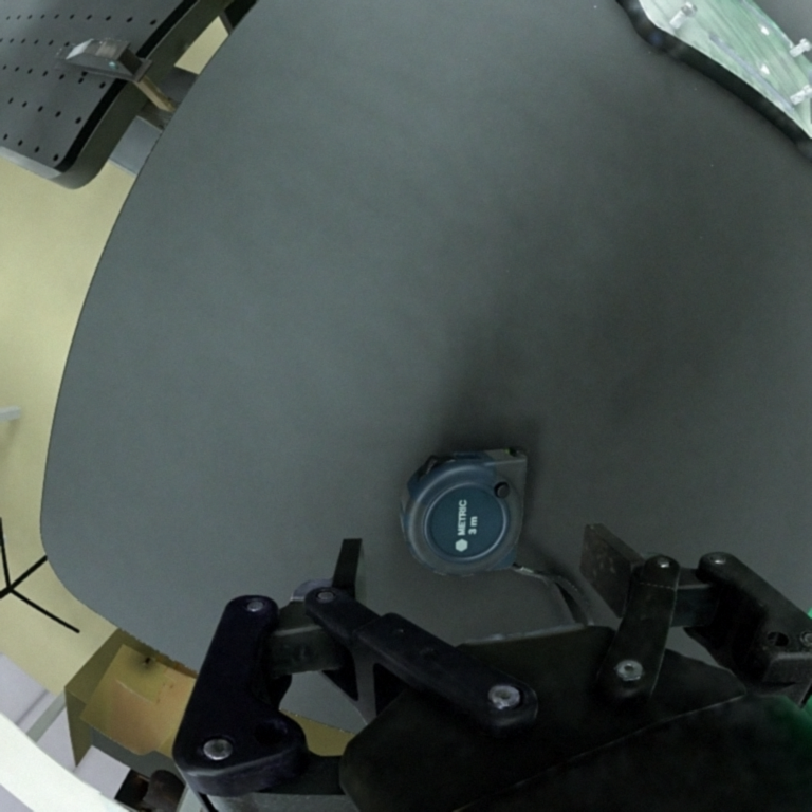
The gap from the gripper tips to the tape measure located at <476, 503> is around 31 mm.
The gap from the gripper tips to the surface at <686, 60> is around 362 mm.
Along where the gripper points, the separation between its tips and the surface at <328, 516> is 62 mm.
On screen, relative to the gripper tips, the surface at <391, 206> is higher.
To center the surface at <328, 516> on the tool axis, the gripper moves 66 mm to the left and 13 mm down.
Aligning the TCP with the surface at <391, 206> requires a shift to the left.
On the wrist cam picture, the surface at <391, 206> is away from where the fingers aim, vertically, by 153 mm up.
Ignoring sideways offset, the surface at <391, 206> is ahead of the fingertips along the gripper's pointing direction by 61 mm.
